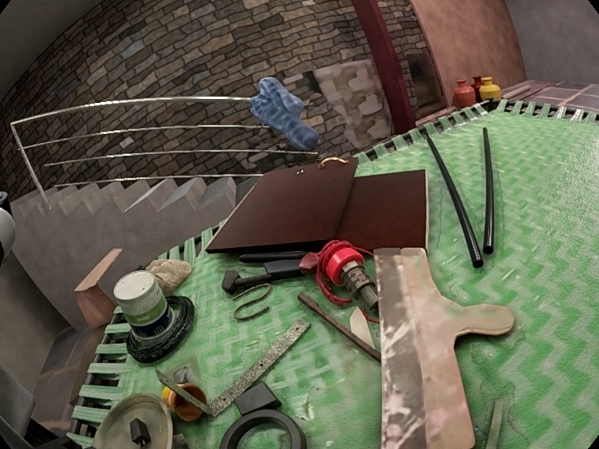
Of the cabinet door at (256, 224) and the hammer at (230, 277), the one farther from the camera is the cabinet door.
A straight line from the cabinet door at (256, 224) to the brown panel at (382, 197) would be 0.31 meters long.
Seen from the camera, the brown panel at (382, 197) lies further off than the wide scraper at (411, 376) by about 0.32 meters.
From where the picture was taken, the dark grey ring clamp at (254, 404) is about 0.26 meters away.
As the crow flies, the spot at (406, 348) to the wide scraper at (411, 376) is 0.04 meters.
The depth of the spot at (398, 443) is 0.17 meters.
